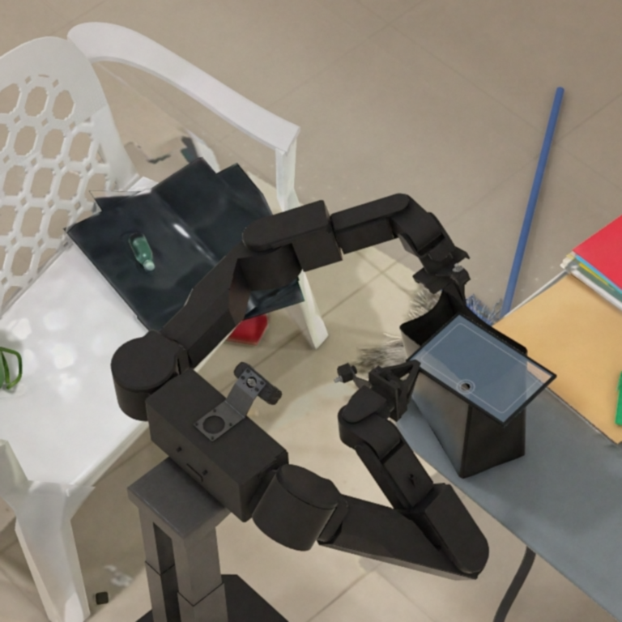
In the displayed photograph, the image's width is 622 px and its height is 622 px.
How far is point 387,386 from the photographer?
4410 millimetres

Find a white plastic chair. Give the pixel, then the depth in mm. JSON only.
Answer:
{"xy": [51, 456], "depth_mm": 5212}

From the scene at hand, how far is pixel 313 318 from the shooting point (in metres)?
5.86

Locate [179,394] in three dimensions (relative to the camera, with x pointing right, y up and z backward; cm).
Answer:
(-23.5, -15.0, -435.3)

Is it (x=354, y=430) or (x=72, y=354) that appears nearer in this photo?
(x=354, y=430)

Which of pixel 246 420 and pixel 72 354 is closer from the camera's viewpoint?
pixel 246 420

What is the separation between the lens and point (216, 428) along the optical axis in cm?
430.3

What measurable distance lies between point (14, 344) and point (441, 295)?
119.1 cm

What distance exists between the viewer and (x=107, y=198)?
18.560 feet

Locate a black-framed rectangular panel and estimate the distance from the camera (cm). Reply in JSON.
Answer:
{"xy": [488, 357], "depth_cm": 448.7}

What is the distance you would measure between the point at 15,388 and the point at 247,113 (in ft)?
2.70

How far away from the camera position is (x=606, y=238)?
200.84 inches

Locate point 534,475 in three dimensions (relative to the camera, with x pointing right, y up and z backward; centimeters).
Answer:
(43.7, -32.1, -477.3)

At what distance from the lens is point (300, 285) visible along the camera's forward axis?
226.33 inches

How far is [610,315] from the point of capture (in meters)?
5.00

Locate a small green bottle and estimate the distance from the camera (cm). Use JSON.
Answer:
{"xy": [141, 243], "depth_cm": 550.9}

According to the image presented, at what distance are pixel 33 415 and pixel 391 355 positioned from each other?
3.279 ft

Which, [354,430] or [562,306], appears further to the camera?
[562,306]

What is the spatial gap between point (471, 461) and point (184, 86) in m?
1.33

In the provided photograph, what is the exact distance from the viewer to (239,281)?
4568mm
